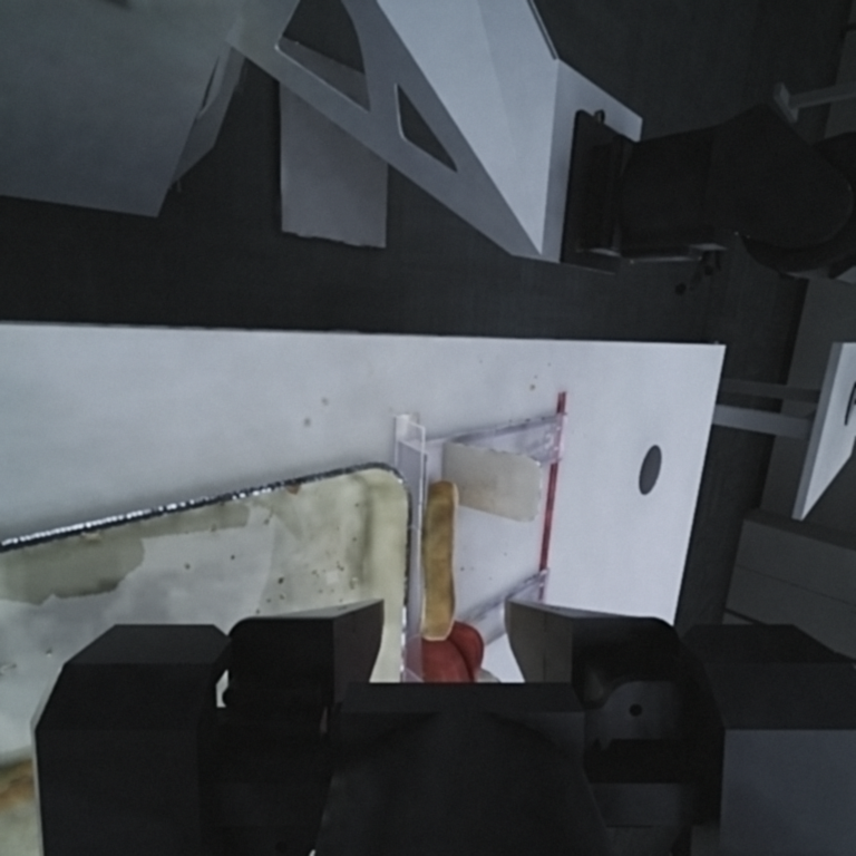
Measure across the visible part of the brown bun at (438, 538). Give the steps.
True size ~ 8.0 cm
Endpoints: (437, 639), (440, 480)
Size in pixels = sqrt((440 - 437)**2 + (639 - 480)**2) = 159 px
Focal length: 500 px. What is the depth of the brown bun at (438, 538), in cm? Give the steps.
Distance from the camera = focal length * true size / size in pixels = 500 * 8.0 / 159 = 25.2 cm
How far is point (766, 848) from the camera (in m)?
0.104
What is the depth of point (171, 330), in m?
0.186
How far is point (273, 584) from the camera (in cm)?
23.7
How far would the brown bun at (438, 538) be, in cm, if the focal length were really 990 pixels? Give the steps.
Distance from the camera = focal length * true size / size in pixels = 990 * 8.0 / 159 = 49.8 cm
